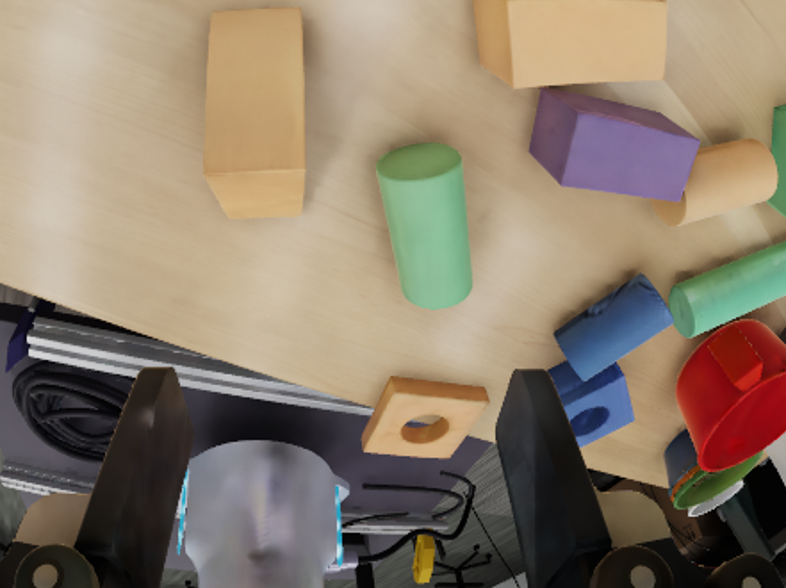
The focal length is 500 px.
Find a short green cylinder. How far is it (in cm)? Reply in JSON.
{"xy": [405, 182], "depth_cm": 19.7}
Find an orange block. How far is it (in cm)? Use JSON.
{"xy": [565, 15], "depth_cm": 14.6}
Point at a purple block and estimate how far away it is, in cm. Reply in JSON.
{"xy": [628, 154], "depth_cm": 18.8}
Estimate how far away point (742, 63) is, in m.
0.184
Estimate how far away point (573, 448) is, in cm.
7.1
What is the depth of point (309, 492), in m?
0.427
